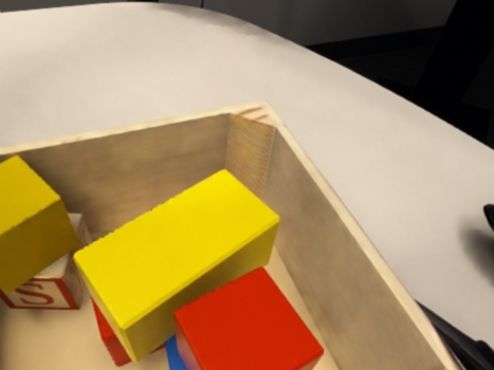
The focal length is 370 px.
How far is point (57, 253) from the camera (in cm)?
13.4
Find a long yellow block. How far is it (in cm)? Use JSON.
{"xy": [144, 256], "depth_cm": 10.5}
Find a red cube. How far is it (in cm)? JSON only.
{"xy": [271, 345], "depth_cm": 9.0}
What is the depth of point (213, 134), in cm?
15.7
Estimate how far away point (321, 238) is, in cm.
13.2
